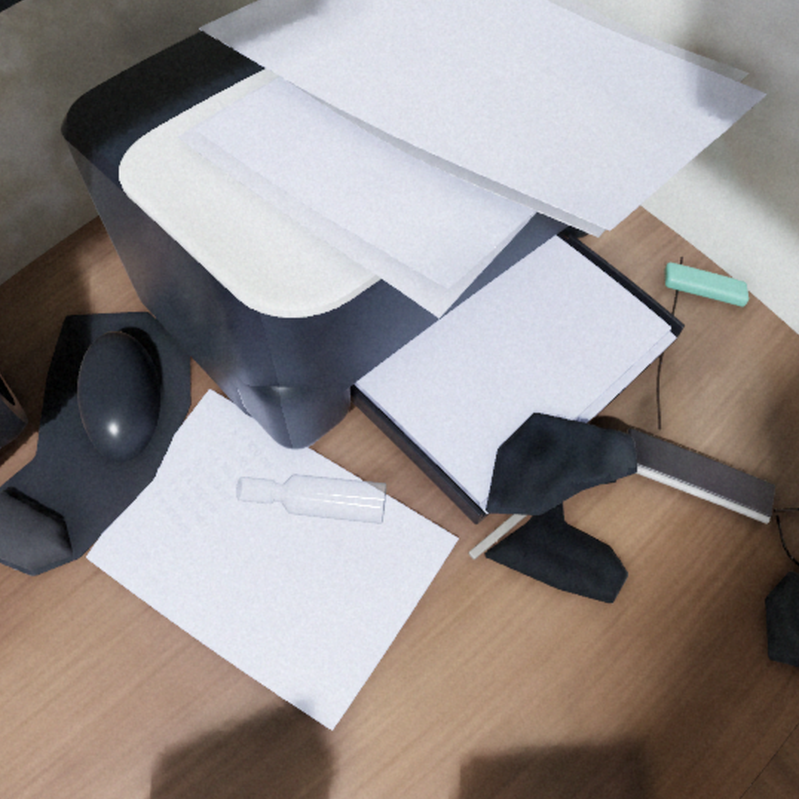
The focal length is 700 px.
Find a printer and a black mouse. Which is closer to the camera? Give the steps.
Printer: pixel (345, 239), depth: about 29.5 cm
Black mouse: pixel (124, 422), depth: about 46.1 cm
Compare the depths: 29.5 < 46.1
Closer: printer
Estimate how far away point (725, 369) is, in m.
0.479
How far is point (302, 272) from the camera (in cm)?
29.8
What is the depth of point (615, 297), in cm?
48.4
